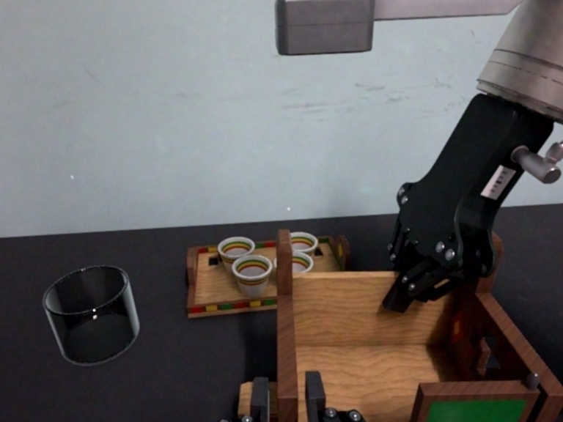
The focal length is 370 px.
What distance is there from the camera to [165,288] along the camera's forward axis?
394 mm

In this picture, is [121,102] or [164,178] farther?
[164,178]

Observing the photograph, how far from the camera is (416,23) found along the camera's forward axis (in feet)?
1.48

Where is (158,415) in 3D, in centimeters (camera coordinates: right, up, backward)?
(-8.9, -14.9, -26.6)

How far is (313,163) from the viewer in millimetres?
518

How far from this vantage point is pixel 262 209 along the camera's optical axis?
540mm

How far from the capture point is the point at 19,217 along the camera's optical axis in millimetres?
499

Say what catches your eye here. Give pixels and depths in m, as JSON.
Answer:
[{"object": "cup", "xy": [254, 271], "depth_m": 0.385}, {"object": "end board", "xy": [286, 318], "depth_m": 0.216}]

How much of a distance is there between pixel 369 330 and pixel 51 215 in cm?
45.3

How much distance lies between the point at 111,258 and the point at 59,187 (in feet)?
0.44

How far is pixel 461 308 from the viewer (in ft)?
0.83

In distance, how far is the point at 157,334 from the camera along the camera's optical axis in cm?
33.6

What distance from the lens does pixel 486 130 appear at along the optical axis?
198mm

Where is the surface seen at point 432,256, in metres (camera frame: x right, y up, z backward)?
(0.090, -0.027, -0.219)

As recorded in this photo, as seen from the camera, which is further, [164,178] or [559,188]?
[559,188]

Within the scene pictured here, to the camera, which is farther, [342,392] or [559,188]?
[559,188]

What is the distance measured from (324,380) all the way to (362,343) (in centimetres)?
4.4

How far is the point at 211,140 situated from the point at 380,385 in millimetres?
354
